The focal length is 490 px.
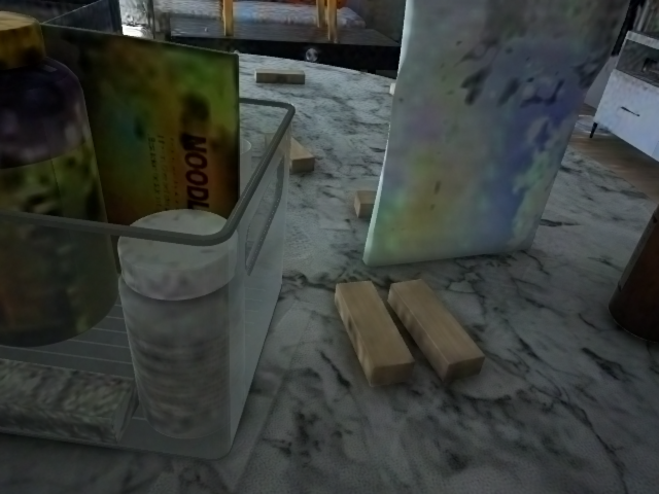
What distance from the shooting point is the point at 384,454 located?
0.788 feet

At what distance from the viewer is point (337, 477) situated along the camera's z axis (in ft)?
0.749

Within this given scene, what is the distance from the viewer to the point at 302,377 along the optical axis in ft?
0.906

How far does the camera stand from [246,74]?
78.5 centimetres

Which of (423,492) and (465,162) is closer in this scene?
(423,492)

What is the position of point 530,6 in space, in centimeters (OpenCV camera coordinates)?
(11.2, -13.4, 27.6)

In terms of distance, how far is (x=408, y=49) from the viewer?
0.900 ft

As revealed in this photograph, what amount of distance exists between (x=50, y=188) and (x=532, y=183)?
1.040 feet

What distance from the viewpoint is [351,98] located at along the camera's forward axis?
0.727m

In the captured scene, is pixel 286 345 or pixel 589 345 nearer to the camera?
pixel 286 345

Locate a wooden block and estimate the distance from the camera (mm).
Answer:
[463,355], 279 mm

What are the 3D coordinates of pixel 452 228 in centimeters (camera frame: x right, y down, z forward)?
(9.3, -1.4, 37.3)

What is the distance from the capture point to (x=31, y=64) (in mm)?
218

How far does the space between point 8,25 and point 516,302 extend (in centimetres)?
33.2

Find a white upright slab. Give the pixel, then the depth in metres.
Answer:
(470,143), 0.334 metres

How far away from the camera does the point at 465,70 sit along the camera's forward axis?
0.296m

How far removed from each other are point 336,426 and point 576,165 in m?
0.476

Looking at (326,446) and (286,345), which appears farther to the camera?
(286,345)

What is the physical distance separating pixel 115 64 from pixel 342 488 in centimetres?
23.5
